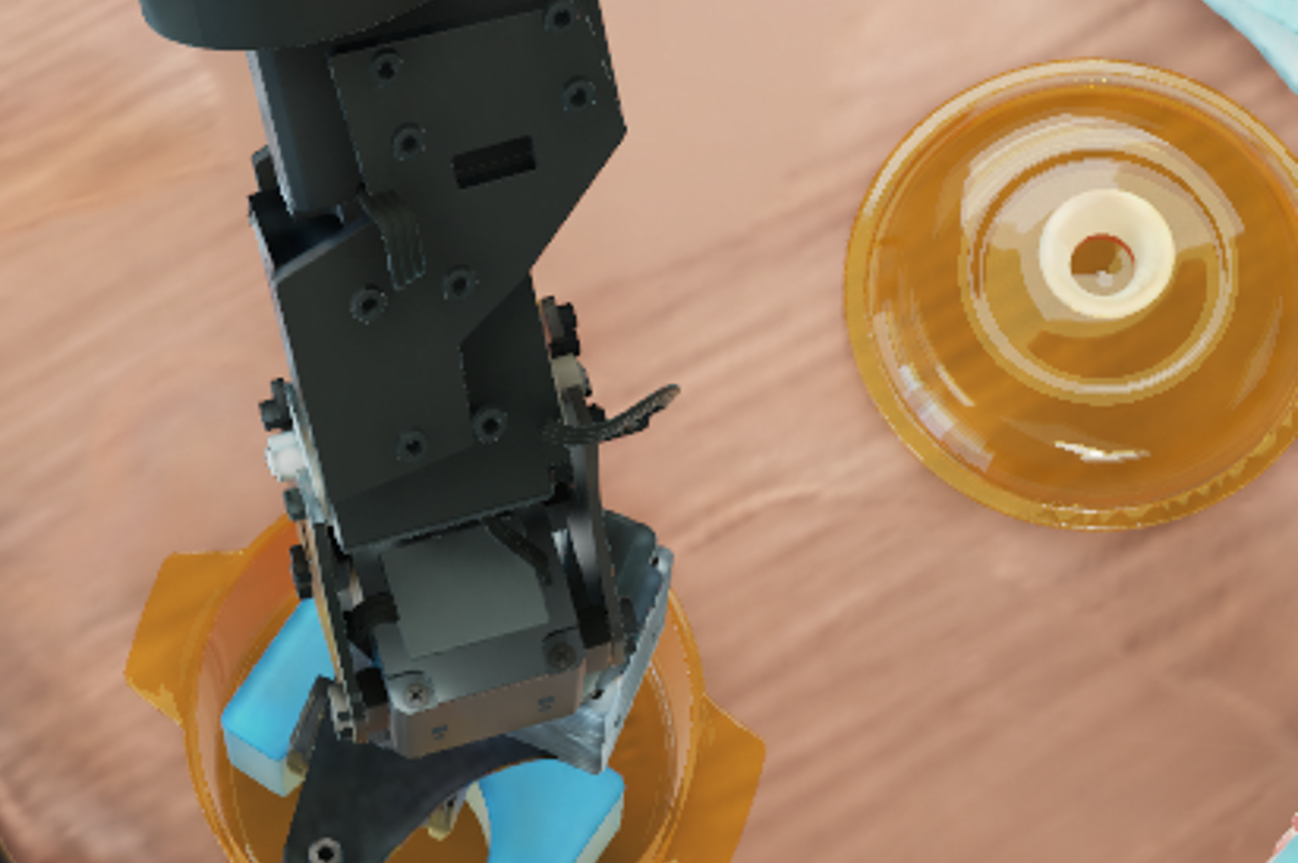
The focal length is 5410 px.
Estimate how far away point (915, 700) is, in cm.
95.0
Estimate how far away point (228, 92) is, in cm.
98.6
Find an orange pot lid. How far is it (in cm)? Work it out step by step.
Position in the image: (1088, 357)
Edges: (1071, 57), (1071, 529)
Apparent span = 529 - 57 = 472 px
Real span ≈ 8.7 cm
Distance = focal length · real span / apparent span = 5410 · 8.7 / 472 = 99.7 cm
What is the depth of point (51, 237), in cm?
98.2
